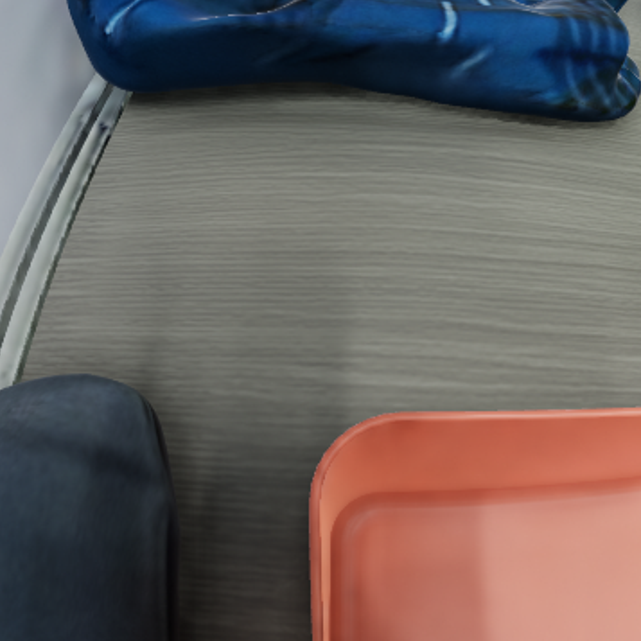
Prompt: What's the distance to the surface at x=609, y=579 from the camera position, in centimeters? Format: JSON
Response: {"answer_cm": 11.2}

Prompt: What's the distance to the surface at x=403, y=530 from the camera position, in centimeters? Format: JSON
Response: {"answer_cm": 12.3}

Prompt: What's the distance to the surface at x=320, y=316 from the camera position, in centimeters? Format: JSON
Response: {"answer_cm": 15.9}

